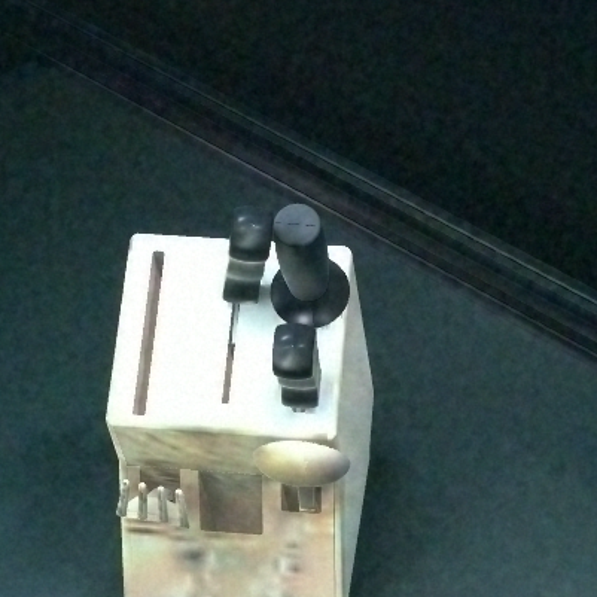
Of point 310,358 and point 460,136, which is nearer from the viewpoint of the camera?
point 310,358

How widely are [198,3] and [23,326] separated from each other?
7.30 inches

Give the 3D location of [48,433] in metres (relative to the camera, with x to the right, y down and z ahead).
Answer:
(-0.094, 0.051, 0.998)

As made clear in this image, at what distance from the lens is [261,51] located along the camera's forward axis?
44.87 inches

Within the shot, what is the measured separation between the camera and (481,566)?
937 millimetres

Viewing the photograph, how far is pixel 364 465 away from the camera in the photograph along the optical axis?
0.949 m

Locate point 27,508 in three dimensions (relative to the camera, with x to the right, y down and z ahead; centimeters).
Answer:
(-9.8, 7.6, 96.3)

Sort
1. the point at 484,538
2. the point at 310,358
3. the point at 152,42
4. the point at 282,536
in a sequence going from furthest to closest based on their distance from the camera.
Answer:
the point at 152,42
the point at 484,538
the point at 282,536
the point at 310,358

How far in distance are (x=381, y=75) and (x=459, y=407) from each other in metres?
0.156

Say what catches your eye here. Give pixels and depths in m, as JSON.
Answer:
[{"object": "toy spoon", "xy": [286, 463], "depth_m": 0.835}, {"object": "toy kitchen knife", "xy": [244, 234], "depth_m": 0.798}, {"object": "sharpening steel", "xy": [299, 237], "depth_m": 0.797}, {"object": "toy fork", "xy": [145, 509], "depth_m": 0.836}]

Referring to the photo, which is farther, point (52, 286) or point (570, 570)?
point (52, 286)

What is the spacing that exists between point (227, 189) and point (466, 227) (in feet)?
0.378

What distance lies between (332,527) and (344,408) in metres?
0.047

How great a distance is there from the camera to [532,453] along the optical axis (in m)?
0.988

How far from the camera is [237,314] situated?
0.849m

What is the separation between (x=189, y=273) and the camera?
855mm

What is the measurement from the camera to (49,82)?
1.204 meters

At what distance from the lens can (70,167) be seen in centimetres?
114.9
